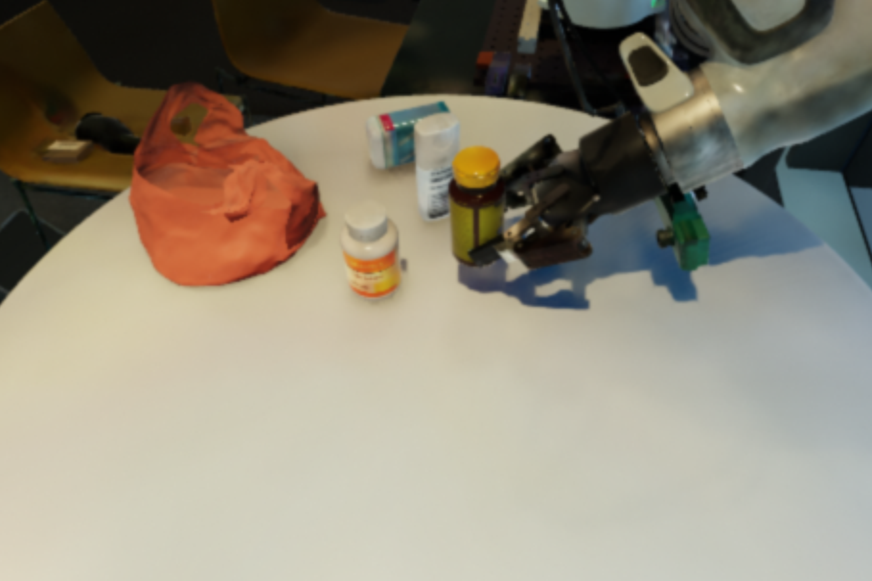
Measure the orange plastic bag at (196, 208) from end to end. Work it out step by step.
Actual size ~ 19.4 cm
Endpoints: (150, 258), (263, 138)
Apparent size = sqrt((263 - 150)**2 + (258 - 138)**2) = 165 px
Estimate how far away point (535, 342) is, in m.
0.595
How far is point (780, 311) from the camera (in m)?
0.597
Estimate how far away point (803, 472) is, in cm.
50.0
